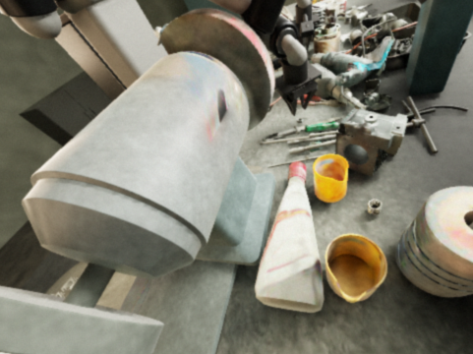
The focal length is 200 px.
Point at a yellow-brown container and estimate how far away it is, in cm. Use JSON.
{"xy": [344, 265], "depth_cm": 31.3}
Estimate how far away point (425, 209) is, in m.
0.217
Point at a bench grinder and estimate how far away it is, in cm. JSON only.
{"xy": [196, 222], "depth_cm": 19.3}
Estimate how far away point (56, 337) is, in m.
0.115
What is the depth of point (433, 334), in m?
0.245
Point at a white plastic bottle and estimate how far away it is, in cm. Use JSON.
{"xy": [294, 281], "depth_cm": 26.4}
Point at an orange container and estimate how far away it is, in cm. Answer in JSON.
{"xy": [334, 173], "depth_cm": 40.1}
